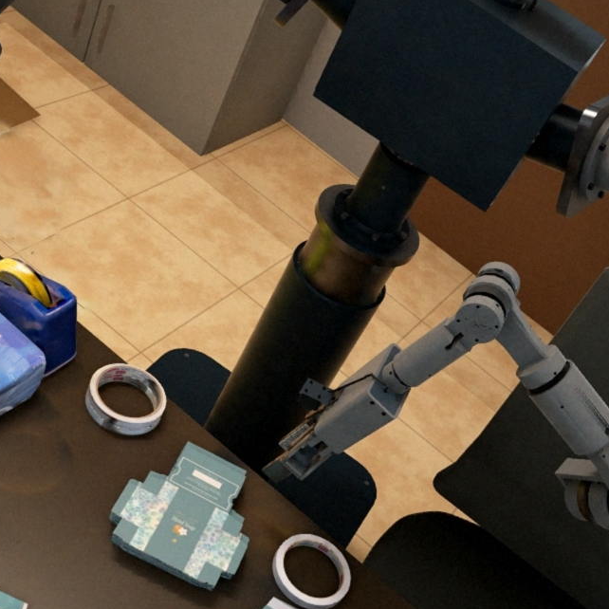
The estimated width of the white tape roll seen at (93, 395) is 96 mm.
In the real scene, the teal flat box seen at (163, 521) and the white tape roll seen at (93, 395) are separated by 190 mm, point to point.
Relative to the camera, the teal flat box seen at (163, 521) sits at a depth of 1086 mm.
